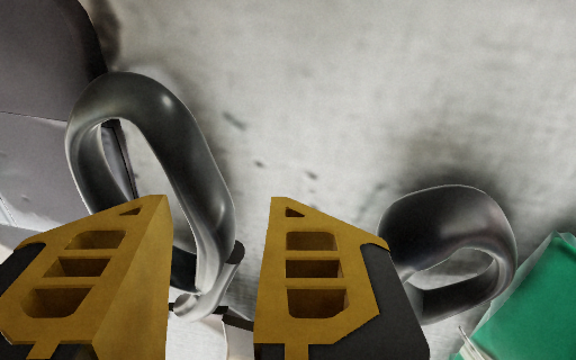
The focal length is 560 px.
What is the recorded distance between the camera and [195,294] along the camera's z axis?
7.68 inches

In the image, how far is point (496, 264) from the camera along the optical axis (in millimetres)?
158

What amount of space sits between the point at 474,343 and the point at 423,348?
12.5 centimetres

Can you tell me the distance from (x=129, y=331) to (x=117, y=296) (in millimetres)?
11

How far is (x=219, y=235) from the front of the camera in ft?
0.542

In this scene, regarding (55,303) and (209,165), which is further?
(209,165)

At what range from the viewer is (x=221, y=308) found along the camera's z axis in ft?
0.711

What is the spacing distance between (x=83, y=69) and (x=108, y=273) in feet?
0.223

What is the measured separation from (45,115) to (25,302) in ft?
0.275

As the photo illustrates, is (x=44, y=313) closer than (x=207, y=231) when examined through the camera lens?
Yes

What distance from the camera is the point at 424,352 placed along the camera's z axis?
3.30 inches

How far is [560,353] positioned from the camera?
6.42 inches

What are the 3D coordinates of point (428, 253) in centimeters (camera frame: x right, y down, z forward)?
(3.6, 1.9, 14.4)

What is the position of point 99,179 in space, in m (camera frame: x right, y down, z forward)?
(-0.055, 0.000, 0.165)

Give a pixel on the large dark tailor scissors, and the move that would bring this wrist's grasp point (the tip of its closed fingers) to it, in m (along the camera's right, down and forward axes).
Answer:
(124, 93), offset (-0.022, -0.030, -0.012)

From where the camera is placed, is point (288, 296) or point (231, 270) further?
point (231, 270)

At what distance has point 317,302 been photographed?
0.103 metres

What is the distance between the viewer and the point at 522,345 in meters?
0.174
